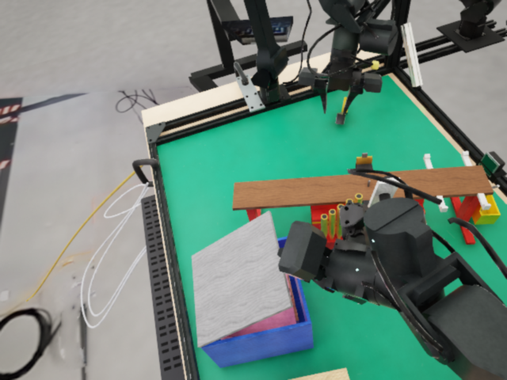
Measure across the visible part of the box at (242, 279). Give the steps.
Real size ≈ 24.0 cm
Edges: (231, 231), (260, 359)
Size in the image = √((260 - 231)² + (359 - 231)²) = 131 px
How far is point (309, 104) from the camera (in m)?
1.089
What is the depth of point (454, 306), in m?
0.346
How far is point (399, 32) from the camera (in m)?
1.022
